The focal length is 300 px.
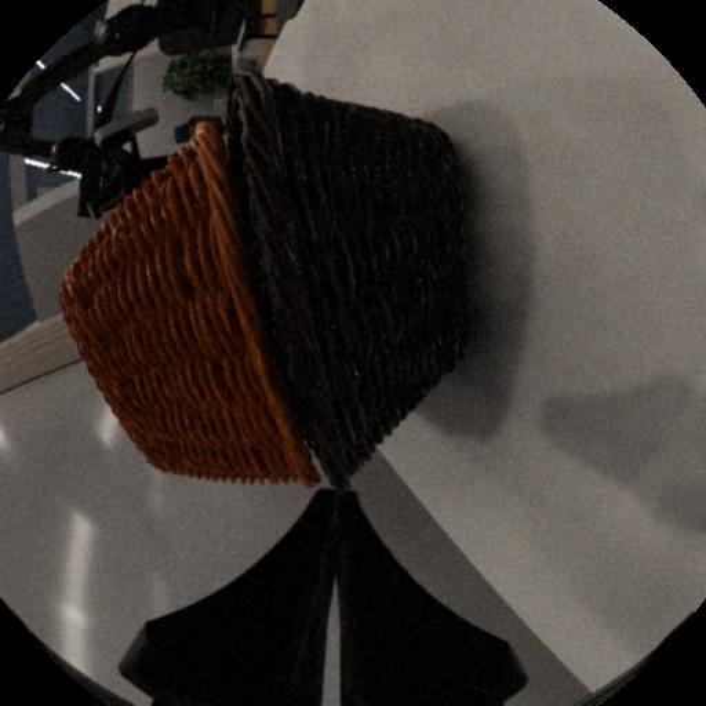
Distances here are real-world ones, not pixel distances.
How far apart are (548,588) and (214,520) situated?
33.9cm

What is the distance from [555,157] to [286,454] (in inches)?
6.83

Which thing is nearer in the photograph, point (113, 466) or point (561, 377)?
point (561, 377)

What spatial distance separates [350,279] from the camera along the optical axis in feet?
0.309

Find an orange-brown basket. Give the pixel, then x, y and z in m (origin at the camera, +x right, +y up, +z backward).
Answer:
(141, 257), at (-0.076, 0.035, -0.084)

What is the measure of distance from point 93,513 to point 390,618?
484 mm

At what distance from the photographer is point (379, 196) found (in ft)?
0.310

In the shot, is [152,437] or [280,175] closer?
[280,175]

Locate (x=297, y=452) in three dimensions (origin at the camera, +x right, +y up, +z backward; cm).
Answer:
(-2.5, -4.4, -12.4)

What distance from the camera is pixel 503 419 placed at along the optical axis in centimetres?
14.9

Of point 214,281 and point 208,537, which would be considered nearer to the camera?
point 214,281

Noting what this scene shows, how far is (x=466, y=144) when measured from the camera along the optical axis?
0.114 m

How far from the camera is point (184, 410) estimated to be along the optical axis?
116 mm

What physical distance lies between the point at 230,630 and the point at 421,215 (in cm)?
13.9

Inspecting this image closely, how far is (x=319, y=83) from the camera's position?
0.709 feet

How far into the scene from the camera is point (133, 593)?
0.181 m

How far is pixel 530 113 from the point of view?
0.077 meters

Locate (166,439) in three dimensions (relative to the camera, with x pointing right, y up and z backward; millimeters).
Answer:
(-93, -43, -123)
